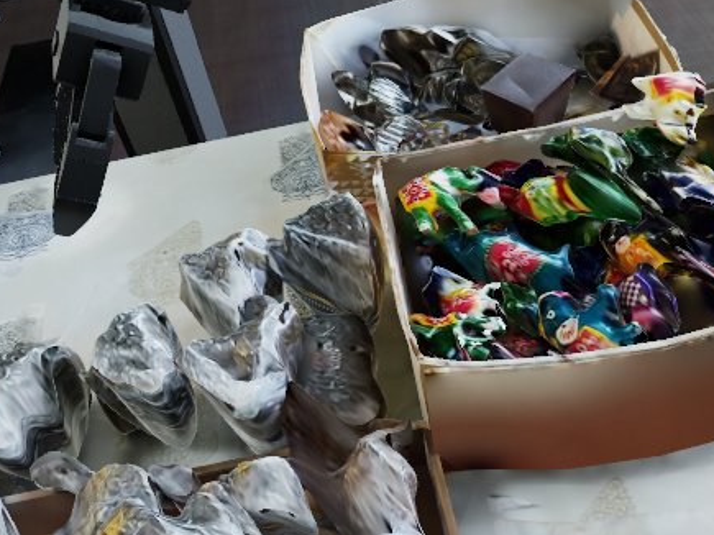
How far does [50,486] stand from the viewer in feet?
2.238

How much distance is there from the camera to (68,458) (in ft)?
2.278

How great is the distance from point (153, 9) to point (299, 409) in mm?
798

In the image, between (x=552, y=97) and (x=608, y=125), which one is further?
(x=552, y=97)

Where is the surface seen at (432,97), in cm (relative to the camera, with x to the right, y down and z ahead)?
(8.9, -19.9, 101.7)

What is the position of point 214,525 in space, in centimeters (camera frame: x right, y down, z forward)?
(-9.2, 16.8, 57.1)

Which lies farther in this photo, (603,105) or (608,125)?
(603,105)

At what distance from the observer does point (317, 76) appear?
102.7cm

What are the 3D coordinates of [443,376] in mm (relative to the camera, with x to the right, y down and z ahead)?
(63, 78, 617)

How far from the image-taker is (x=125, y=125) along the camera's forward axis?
4.693ft

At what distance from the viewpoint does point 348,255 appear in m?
0.735

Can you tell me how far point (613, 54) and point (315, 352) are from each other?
1.783ft

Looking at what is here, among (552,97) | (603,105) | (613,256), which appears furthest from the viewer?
(603,105)

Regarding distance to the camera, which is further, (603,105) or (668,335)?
(603,105)

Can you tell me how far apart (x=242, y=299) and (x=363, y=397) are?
4.98 inches

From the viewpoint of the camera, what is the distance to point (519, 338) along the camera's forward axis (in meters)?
0.701

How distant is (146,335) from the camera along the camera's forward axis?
0.688m

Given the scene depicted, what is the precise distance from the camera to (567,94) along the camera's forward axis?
89.7 centimetres

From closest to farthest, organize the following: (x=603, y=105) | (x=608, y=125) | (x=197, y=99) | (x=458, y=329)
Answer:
(x=458, y=329)
(x=608, y=125)
(x=603, y=105)
(x=197, y=99)

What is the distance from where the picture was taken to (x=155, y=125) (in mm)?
1414

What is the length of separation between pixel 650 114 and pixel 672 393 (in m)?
0.265

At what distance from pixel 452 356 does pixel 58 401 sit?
317mm

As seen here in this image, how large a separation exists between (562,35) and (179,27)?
0.591 metres
